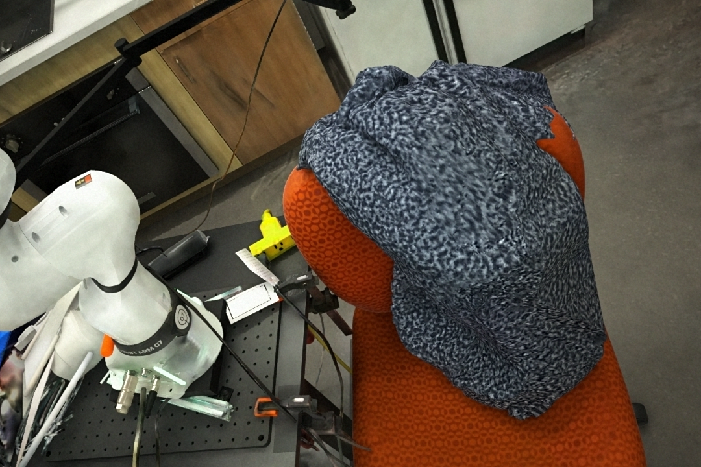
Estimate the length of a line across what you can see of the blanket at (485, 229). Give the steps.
Physical span ≈ 62.3 cm
Opposite edges: (385, 65), (579, 382)
Apparent span = √((579 − 385)² + (382 − 65)²) = 372 px
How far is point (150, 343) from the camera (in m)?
0.881
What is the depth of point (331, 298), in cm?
110.9
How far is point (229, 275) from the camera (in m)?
1.149
